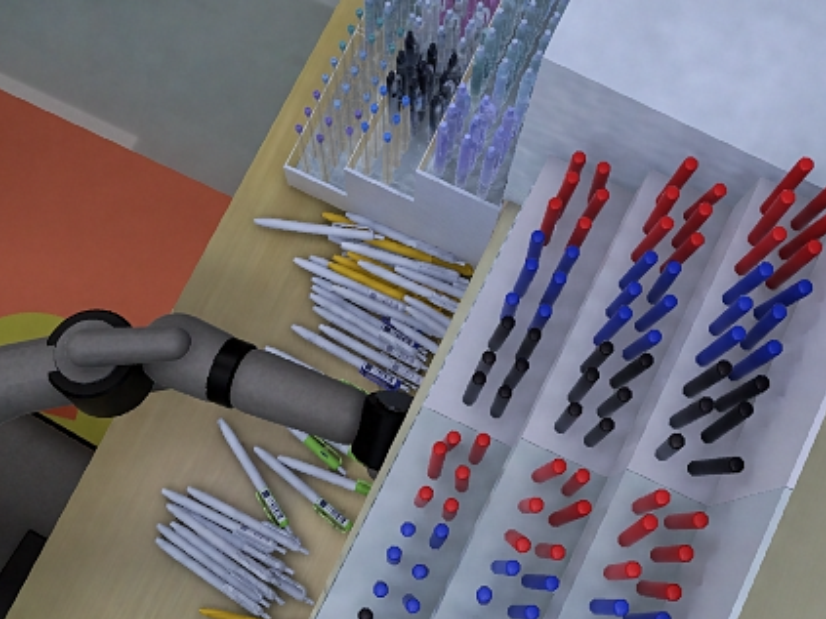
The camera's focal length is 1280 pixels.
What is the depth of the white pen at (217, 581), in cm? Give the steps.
Real size ≈ 14.4 cm
Endpoints: (156, 539), (269, 618)
Size in the image = √((269 − 156)² + (618 − 539)²) = 138 px
Depth = focal length × real size ÷ size in the image = 1280 × 14.4 ÷ 138 = 133.6 cm
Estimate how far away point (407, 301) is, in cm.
138.4
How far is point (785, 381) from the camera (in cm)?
75.4
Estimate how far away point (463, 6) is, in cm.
125.5
